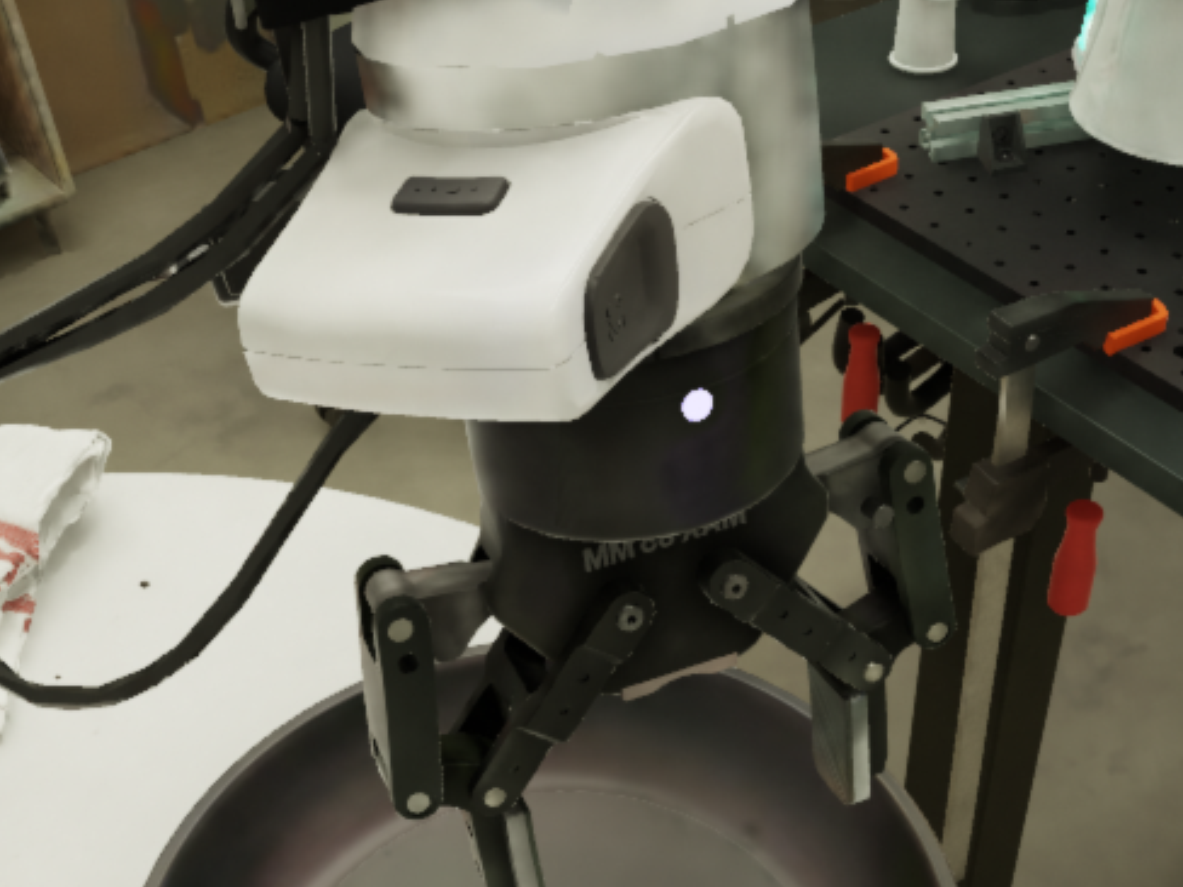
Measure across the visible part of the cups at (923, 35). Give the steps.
Real size ≈ 4.4 cm
Endpoints: (923, 0), (923, 72)
Size in pixels = 72 - 0 = 72 px
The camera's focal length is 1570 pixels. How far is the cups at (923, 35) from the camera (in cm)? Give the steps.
Depth = focal length · real size / size in pixels = 1570 · 4.4 / 72 = 95.9 cm
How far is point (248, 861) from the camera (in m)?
0.644
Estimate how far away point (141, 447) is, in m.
2.139
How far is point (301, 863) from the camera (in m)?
0.659
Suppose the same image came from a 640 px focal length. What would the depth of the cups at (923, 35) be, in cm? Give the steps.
Depth = focal length · real size / size in pixels = 640 · 4.4 / 72 = 39.1 cm
